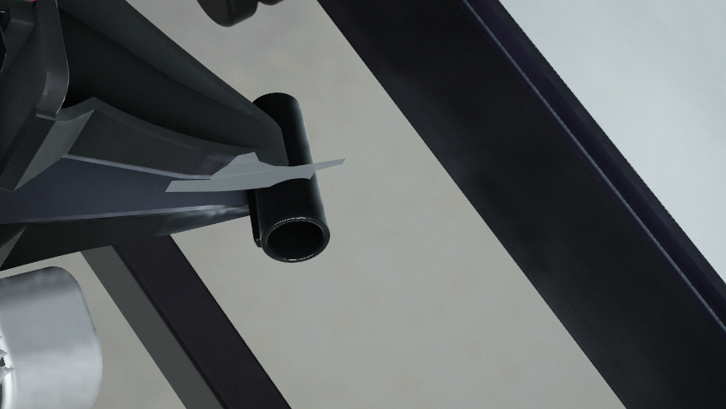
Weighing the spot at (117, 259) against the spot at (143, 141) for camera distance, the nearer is the spot at (143, 141).
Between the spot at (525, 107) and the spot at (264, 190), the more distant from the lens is the spot at (525, 107).
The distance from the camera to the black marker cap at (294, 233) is 689 millimeters.
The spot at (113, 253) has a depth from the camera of 1208 millimeters.
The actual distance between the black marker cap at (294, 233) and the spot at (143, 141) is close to 49 millimeters.
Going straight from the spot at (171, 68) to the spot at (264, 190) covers 31 millimeters.
